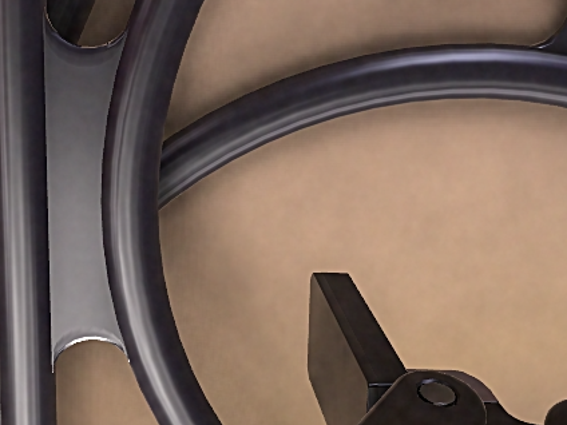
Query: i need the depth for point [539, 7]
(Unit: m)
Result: Its depth is about 0.204 meters.
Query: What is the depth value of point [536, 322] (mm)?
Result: The depth is 240 millimeters.
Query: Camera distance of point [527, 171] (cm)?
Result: Point [527, 171] sits about 22.1 centimeters away.
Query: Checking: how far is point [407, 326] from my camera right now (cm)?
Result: Estimated at 23.3 centimeters.
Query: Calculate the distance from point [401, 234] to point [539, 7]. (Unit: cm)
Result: Around 6.9 centimeters, point to point.
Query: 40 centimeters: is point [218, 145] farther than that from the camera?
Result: nope
